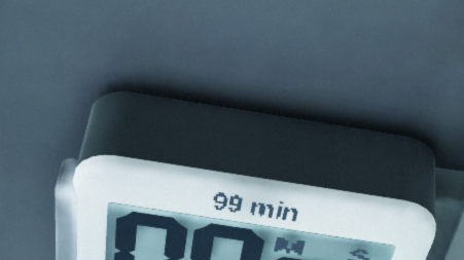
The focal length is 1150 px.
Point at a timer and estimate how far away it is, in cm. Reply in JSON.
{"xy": [169, 208], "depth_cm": 24.9}
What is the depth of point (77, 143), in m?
0.28
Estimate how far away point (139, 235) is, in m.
0.26
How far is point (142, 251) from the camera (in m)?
0.26
